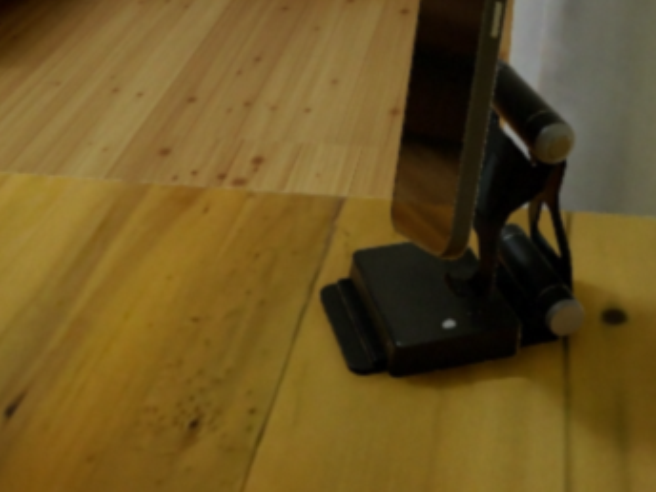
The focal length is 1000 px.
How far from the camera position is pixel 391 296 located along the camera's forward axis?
54.7 centimetres

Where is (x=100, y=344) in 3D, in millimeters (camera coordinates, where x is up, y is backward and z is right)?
(-54, -554, -126)

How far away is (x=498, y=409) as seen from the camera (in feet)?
1.641

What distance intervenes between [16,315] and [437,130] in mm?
270

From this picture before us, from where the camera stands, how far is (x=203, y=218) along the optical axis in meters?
0.663

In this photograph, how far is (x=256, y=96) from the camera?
2.137 m

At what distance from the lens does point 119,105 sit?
6.939 ft

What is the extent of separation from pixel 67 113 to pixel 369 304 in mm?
1665

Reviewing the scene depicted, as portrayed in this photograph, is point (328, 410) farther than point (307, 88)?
No

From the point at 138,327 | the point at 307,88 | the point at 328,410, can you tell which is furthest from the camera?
the point at 307,88

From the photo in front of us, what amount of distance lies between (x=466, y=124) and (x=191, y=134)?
1588 mm

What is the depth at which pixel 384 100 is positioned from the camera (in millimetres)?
2104

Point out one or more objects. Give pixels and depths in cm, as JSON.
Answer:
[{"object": "black folding phone stand", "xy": [466, 313], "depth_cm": 53.2}]

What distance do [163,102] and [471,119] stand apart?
1745 mm

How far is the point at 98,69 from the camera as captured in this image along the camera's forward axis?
227.8 cm

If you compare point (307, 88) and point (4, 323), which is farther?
point (307, 88)

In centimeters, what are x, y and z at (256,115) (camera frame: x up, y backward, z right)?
(26.8, -205.9, -14.7)

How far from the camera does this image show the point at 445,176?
1.539 ft
